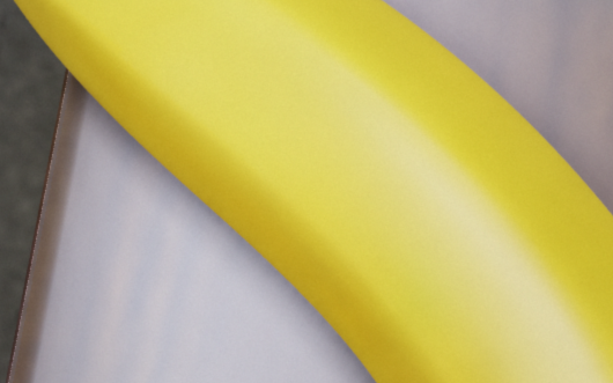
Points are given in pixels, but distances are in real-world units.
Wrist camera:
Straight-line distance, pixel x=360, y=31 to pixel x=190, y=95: 0.9 inches.
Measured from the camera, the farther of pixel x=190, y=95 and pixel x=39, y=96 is pixel x=39, y=96.
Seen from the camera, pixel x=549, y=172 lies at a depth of 8.0 inches.
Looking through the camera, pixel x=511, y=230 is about 7.7 inches away.
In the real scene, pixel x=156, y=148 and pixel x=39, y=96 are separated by 36.1 inches, point to point.
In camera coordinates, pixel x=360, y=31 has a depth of 8.0 inches.
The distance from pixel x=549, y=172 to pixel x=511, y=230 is 0.5 inches.
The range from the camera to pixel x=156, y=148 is 8.4 inches.
